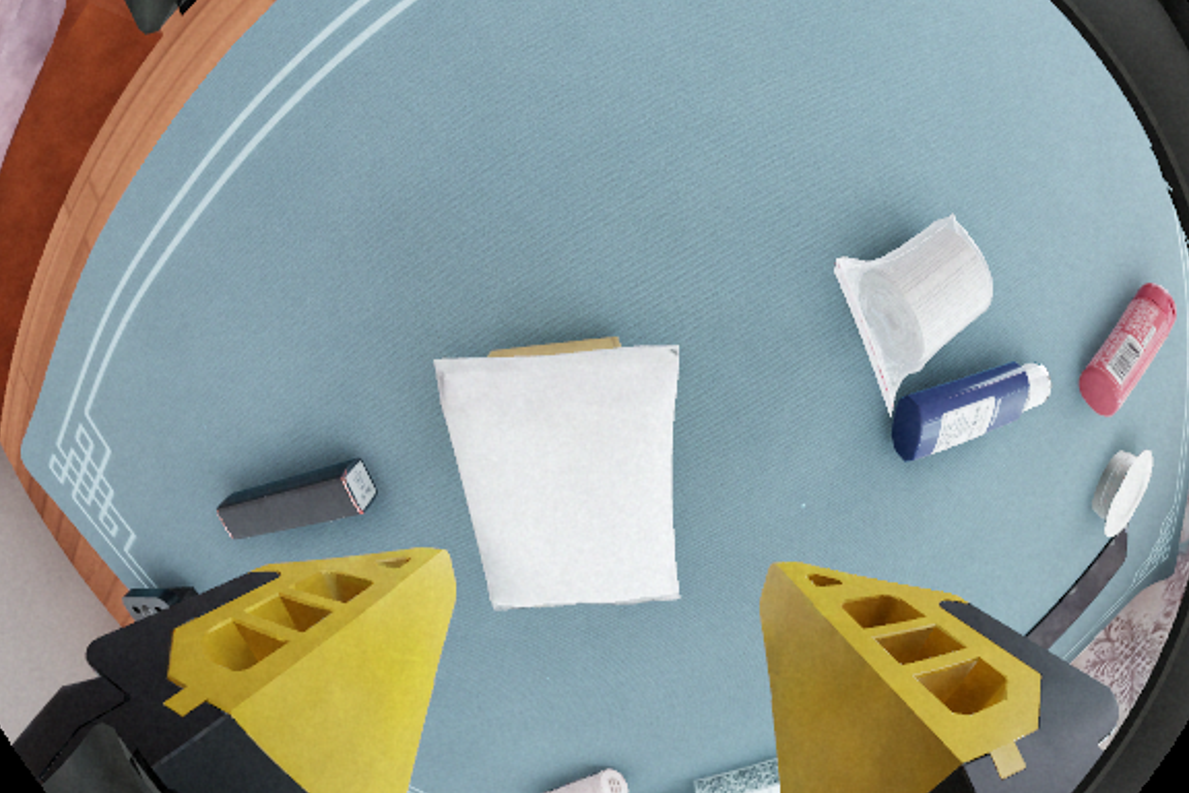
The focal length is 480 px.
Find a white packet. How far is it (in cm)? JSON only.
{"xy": [533, 473], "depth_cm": 10.4}
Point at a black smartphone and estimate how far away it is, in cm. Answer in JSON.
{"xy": [1074, 601], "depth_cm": 22.4}
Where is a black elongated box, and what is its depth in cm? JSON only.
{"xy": [347, 498], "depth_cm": 15.8}
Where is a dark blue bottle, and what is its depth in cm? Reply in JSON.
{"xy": [946, 418], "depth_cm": 15.0}
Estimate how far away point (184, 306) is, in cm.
15.4
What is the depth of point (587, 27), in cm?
13.4
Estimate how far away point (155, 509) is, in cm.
18.2
